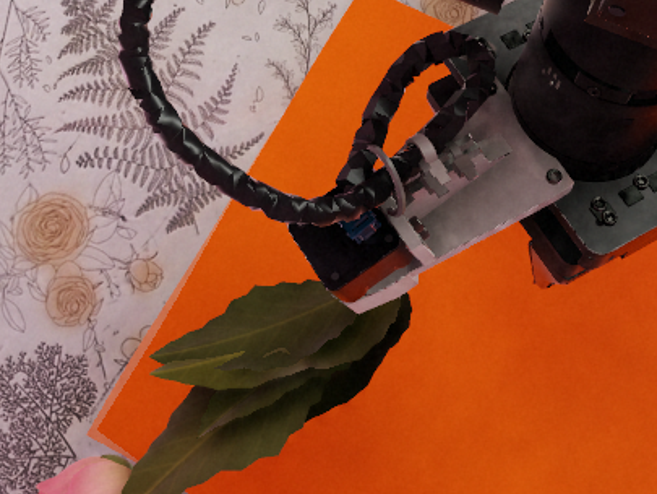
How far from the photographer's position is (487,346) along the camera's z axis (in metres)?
0.699

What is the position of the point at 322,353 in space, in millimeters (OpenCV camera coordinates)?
(-3, 44, 591)

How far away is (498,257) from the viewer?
2.337ft

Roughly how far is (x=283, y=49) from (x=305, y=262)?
0.398ft

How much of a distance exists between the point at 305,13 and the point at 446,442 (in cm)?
24.5

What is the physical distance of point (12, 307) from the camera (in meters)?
0.739

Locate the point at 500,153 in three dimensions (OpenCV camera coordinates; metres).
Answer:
(0.060, -0.032, 0.493)

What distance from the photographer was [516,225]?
2.350ft

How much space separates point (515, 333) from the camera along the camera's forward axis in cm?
69.9

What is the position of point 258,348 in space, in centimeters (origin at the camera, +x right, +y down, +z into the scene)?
(-2.9, 4.2, 60.1)

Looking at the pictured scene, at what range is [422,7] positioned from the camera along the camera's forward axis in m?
0.763

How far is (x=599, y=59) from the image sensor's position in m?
0.441

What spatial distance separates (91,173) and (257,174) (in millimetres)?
89

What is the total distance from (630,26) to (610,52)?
0.060 m

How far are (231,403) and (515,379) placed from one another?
167mm

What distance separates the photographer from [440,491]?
0.680 m

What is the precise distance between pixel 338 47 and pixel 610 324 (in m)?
0.206

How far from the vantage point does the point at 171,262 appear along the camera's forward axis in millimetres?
736
